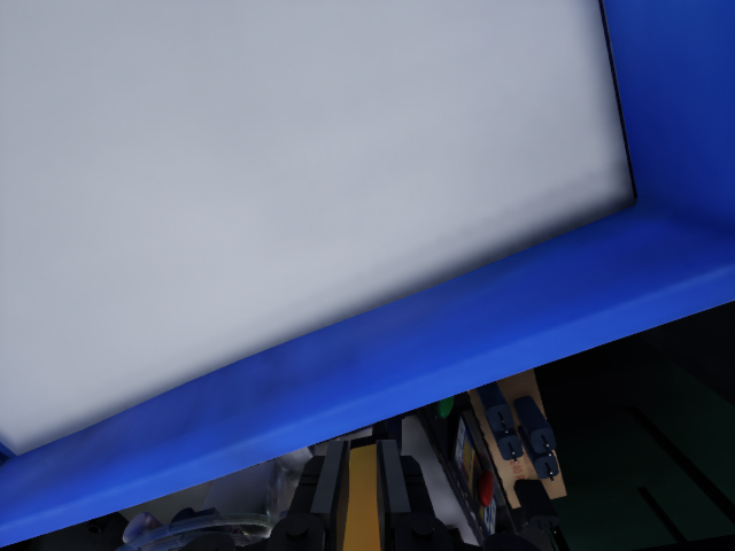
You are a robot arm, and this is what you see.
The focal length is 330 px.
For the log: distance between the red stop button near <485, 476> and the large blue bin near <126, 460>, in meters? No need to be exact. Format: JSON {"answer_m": 0.37}
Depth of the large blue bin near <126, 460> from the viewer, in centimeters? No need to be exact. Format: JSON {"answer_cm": 22}
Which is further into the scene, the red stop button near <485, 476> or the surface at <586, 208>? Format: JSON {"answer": "red stop button near <485, 476>"}
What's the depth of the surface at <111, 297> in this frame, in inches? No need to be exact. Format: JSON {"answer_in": 9}
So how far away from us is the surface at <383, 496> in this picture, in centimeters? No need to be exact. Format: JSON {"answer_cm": 9}
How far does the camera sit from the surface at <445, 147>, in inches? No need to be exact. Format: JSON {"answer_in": 8}
